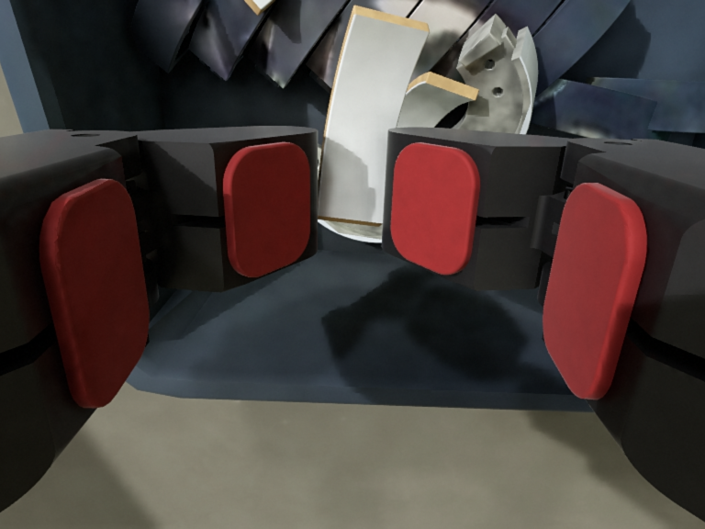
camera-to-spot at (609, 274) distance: 7.1 cm.
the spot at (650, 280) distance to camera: 6.5 cm.
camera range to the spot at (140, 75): 20.6 cm.
